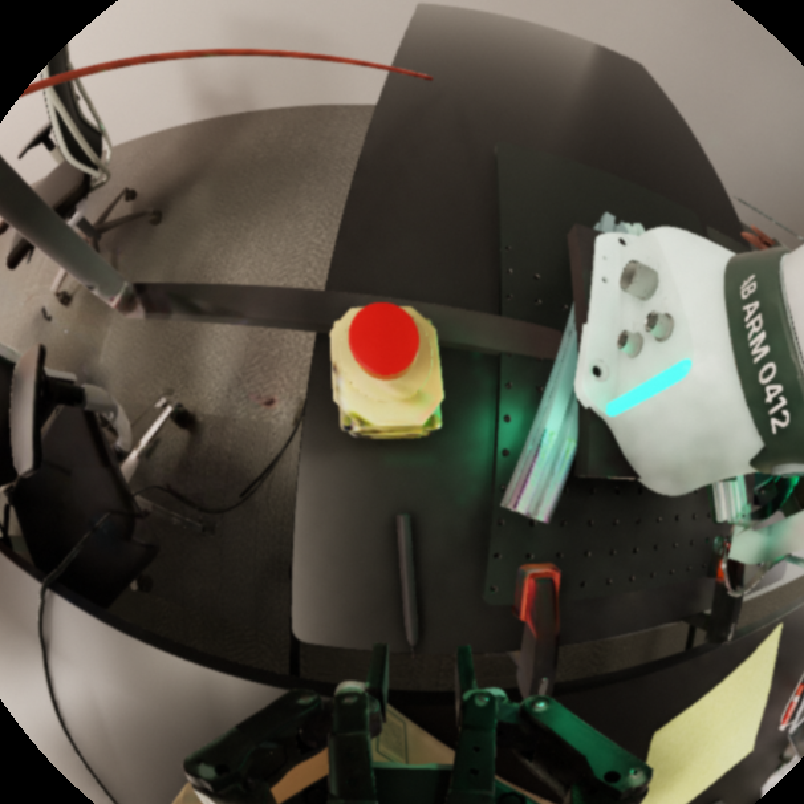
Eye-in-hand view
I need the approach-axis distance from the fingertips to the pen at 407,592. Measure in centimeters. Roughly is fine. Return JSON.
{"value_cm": 9}

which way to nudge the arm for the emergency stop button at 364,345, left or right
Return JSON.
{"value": "left"}

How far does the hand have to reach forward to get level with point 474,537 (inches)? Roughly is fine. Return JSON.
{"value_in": 4}

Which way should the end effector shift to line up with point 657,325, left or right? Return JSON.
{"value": "right"}

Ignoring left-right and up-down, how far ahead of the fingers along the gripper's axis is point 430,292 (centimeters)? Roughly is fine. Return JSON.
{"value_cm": 13}

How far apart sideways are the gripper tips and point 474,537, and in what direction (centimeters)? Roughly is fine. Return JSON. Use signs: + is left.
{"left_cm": -4}

